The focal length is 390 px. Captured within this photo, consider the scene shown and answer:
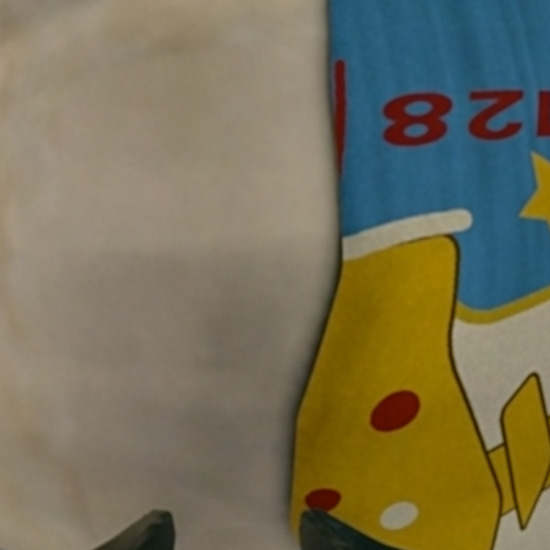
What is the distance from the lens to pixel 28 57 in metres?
0.100

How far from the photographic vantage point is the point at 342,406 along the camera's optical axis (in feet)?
0.349

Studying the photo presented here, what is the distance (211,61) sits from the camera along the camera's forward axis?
3.85 inches

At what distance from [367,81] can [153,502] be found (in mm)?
167

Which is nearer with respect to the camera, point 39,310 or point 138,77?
point 138,77

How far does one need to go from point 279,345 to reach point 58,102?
10.5cm

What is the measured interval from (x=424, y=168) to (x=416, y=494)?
0.110 meters

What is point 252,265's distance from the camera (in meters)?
0.110

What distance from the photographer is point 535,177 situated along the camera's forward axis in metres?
0.093

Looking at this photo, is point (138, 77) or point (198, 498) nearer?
point (138, 77)

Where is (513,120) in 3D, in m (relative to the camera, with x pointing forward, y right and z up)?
(0.090, 0.069, 0.041)

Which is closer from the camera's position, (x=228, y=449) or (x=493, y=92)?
(x=493, y=92)

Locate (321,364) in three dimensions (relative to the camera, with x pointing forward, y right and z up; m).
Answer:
(0.108, 0.013, -0.025)

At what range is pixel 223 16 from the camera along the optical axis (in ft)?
0.309

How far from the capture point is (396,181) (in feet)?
0.320

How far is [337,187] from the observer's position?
0.103 m

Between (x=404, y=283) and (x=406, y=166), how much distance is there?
3.1cm

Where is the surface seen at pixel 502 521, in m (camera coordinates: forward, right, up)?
(0.120, 0.096, -0.102)

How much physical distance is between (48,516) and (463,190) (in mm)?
225

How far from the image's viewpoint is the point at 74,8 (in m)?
0.095

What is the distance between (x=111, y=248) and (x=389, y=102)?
0.301ft
